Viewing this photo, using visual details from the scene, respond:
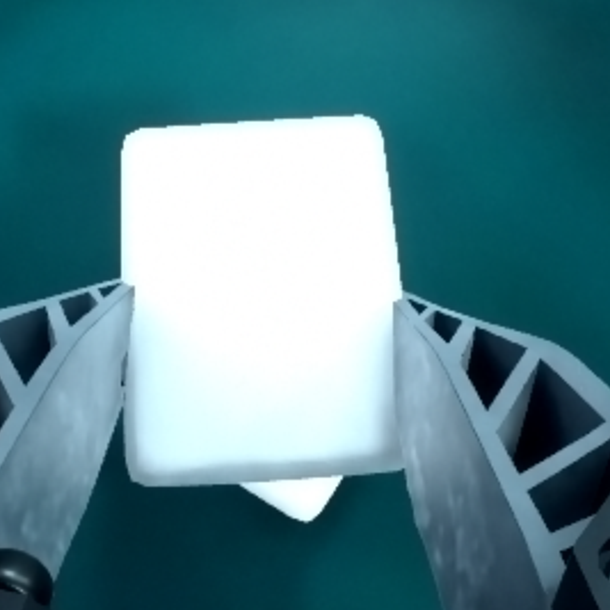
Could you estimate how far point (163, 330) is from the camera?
10.7 cm

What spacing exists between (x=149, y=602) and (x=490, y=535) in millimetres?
121

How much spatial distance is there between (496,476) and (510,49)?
0.165 metres

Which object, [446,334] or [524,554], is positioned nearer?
[524,554]

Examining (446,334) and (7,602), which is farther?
(446,334)

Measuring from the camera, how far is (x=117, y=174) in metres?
0.185

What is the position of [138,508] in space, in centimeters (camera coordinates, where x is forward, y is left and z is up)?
(16.8, 3.8, -4.9)

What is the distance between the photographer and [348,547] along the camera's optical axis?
169mm

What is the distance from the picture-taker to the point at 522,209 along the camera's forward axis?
0.189 metres

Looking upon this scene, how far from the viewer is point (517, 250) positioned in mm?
186

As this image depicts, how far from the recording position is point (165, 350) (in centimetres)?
10.7

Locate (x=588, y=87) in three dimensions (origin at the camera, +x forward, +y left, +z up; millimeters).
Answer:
(198, -83, 60)

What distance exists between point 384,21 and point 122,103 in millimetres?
78

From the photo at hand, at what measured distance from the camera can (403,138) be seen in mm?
191

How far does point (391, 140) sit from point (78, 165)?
83 millimetres

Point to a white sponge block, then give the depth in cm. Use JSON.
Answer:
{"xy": [220, 396], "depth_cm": 10.6}

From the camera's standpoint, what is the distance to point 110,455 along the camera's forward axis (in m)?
0.170
